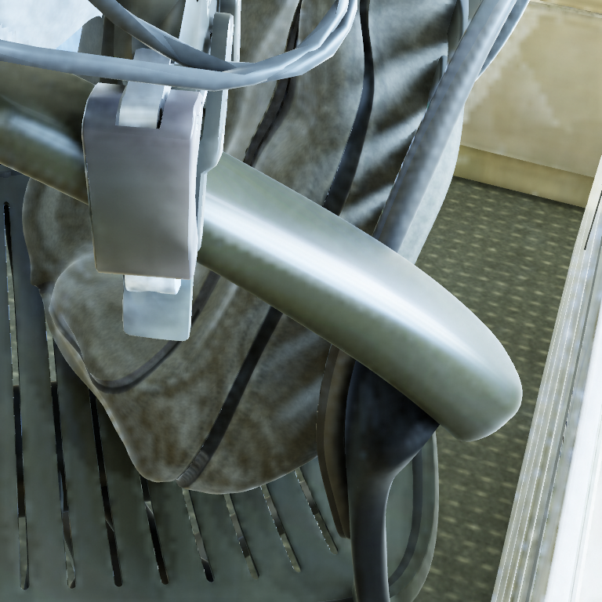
Tell me the distance between the camera and the point at x=160, y=555. Answer in a sentence. The range from the camera to the point at x=160, y=555 is 73 centimeters.
The point at x=13, y=184 vs the point at x=146, y=588: is the first one farther from the camera? Reply YES or NO. YES.
Now determine: the point at x=391, y=499 or the point at x=314, y=342, which is farther from the camera? Answer in a sentence. Depth comparison of the point at x=391, y=499 and the point at x=314, y=342: the farther is the point at x=391, y=499.
